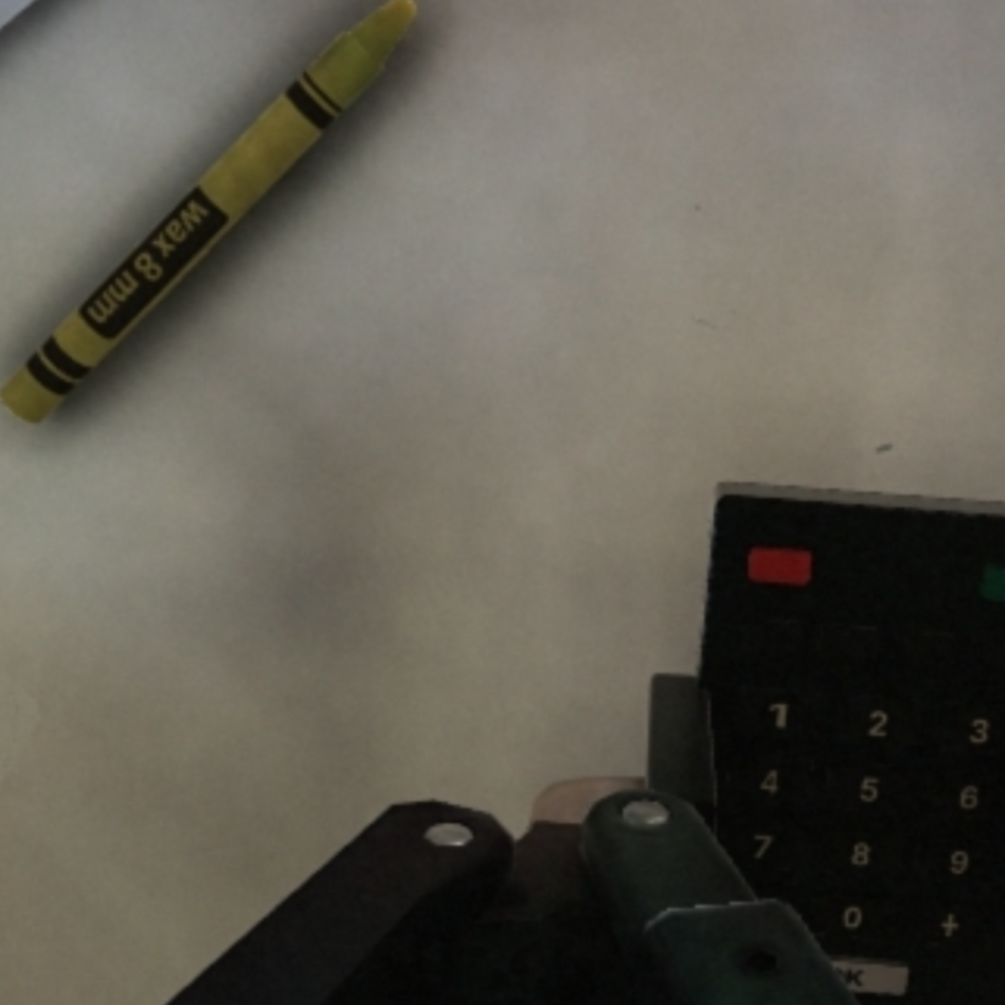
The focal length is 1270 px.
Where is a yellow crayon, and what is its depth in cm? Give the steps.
Location: (280, 148)
Edges: (14, 412), (410, 0)
Span in pixels = √((410 - 14)² + (412 - 0)²) = 571 px
Physical span ≈ 9.0 cm
Depth = focal length · physical span / span in pixels = 1270 · 9.0 / 571 = 20.0 cm
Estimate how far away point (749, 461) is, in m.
0.21
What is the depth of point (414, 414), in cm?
21.1
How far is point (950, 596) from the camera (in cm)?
15.5
